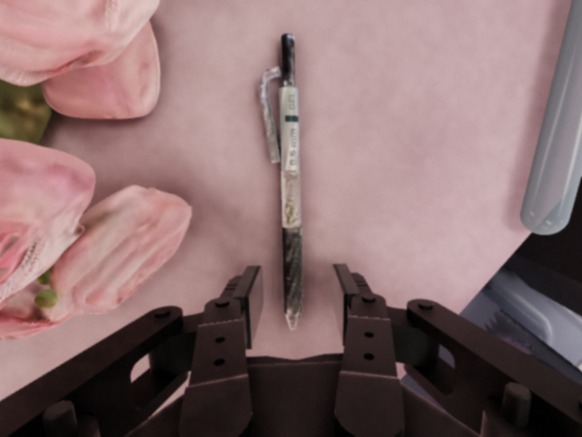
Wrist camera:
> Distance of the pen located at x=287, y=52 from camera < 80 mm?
No.
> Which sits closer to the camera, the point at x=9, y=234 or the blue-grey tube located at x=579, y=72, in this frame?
The point at x=9, y=234.
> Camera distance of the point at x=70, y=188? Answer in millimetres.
88 mm.
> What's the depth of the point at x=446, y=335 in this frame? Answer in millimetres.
87 mm.
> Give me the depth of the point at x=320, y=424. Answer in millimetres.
61 mm.
